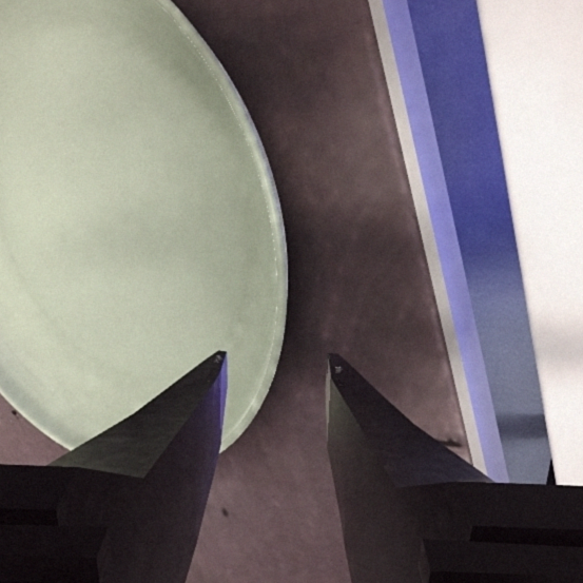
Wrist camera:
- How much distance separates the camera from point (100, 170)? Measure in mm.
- The distance between the lens and point (100, 170) is 214mm.
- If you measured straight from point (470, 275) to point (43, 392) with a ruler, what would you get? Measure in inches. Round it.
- distance from point (470, 275) to point (43, 392) is roughly 32in
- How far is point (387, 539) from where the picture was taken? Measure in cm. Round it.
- Relative to the camera, point (387, 539) sits at a depth of 8cm.
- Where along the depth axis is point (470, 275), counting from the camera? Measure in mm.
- The camera is separated from point (470, 275) by 945mm.
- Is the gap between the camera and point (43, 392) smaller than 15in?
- yes
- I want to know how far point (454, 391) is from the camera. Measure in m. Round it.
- From where the picture was taken, point (454, 391) is about 0.18m away.
